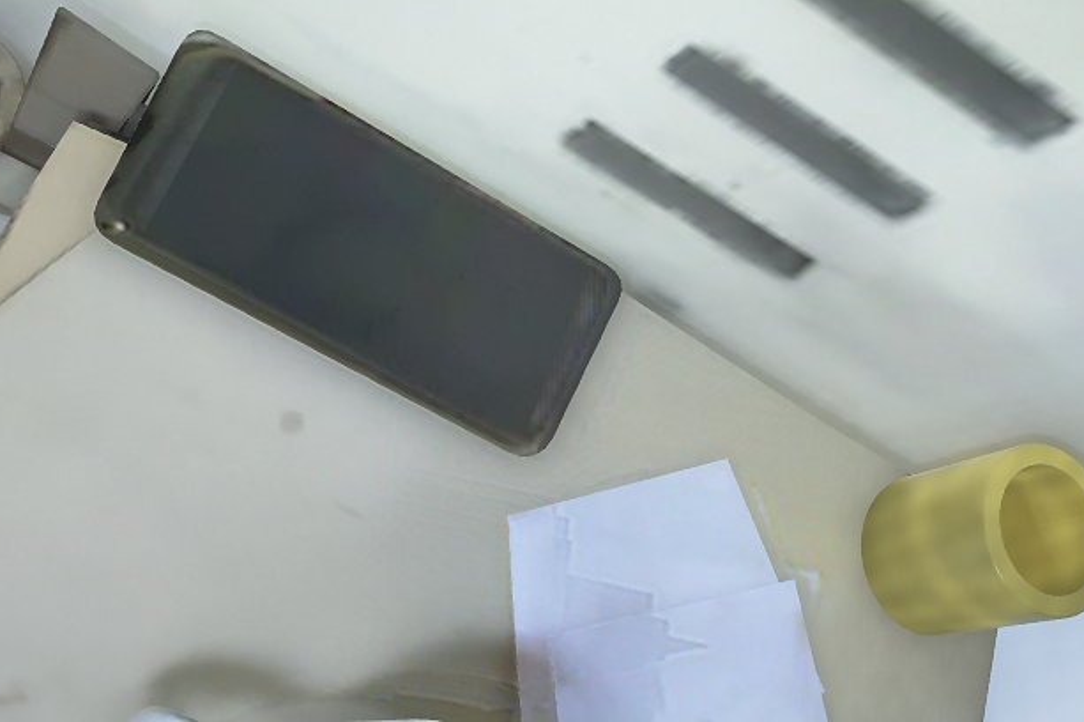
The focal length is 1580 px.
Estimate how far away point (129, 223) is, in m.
0.51
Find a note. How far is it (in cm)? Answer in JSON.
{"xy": [572, 556], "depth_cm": 55.9}
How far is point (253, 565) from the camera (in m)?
0.51
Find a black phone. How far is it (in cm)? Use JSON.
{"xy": [506, 322], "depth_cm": 56.2}
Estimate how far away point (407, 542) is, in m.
0.53
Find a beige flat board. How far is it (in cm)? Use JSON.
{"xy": [27, 253], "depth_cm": 50.2}
